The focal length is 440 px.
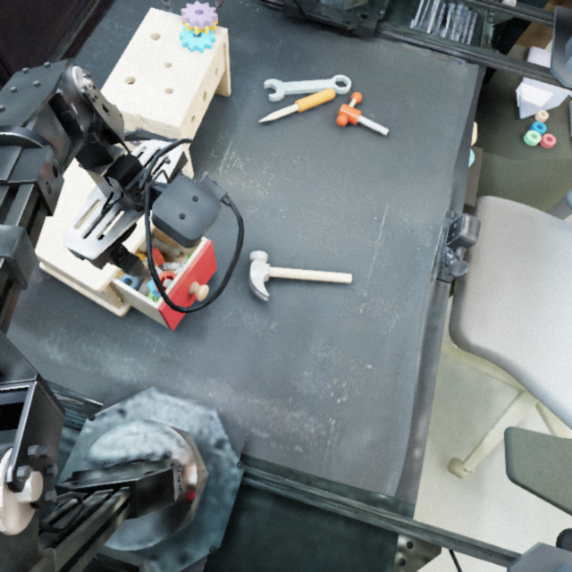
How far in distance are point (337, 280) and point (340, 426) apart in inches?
8.33

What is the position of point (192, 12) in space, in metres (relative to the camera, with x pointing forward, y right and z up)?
(0.655, -0.138, 0.404)

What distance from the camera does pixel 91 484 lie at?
14.23 inches

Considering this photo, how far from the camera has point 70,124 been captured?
31.0 centimetres

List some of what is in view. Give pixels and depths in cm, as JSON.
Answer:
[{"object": "light grey wrench", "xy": [283, 88], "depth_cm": 80.7}, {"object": "purple gear", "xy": [197, 18], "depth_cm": 65.1}, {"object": "hammer", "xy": [256, 267], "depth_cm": 65.0}, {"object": "light blue gear", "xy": [189, 35], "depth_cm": 66.3}, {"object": "orange handled screwdriver", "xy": [307, 104], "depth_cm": 78.9}]

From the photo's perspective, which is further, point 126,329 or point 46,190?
point 126,329

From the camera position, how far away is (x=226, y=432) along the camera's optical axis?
553mm

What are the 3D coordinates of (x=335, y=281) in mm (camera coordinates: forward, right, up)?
(674, 76, 6)

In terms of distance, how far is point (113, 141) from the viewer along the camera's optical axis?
0.383 metres

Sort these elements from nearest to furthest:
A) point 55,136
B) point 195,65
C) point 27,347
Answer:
point 55,136 < point 27,347 < point 195,65

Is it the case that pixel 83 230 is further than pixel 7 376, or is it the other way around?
pixel 83 230

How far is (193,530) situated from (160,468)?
0.150 metres

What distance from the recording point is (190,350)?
2.050 feet

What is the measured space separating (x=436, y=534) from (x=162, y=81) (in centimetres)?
71.1

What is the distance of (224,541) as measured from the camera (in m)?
0.542

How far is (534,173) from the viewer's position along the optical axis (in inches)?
45.33

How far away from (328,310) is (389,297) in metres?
0.098

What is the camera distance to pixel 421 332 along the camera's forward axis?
664mm
